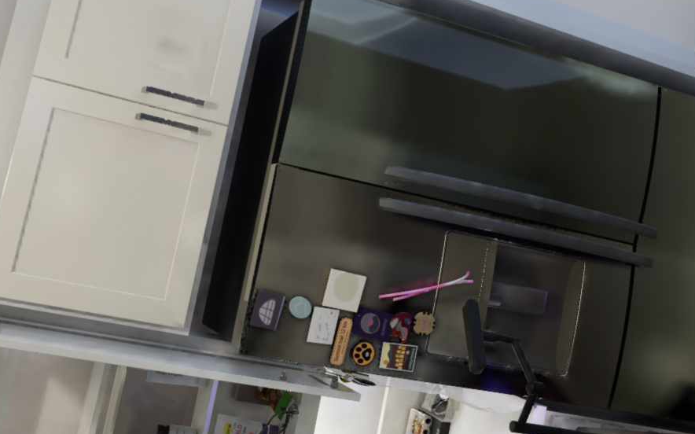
How far off is the plaque fridge magnet at (342,344) from the purple fridge magnet at (269,307) (m)? Round it.
approx. 0.2 m

Estimate depth: the white card fridge magnet at (338,295). (in m) Round it.
approx. 2.2 m

How far into the scene is the purple fridge magnet at (269,307), counting from the camera (m)? Round it.
approx. 2.1 m

does the camera sit more than 1 m from the plaque fridge magnet at (342,344)
Reply YES or NO.
YES

Along the viewing direction, how far away is pixel (60,144) (m)? Round it.
approx. 2.1 m

depth of pixel (541,171)
(in m) Round it.
approx. 2.4 m

